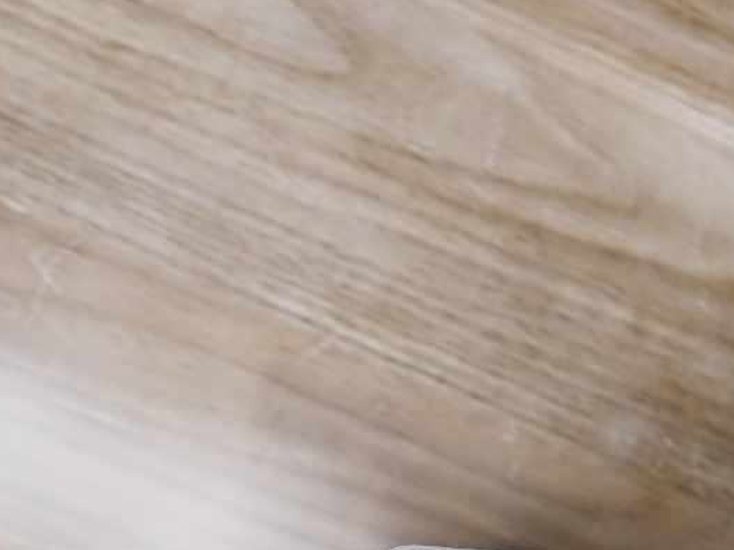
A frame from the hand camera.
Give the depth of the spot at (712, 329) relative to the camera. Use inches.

About 7.7 inches.

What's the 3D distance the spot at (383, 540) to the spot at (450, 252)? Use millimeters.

About 65 millimeters.

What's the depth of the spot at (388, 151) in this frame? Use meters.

About 0.209 meters.

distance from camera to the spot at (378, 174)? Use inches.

About 8.2 inches.

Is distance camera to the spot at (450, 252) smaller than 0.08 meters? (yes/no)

No.

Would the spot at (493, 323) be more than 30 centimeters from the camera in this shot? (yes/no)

No.

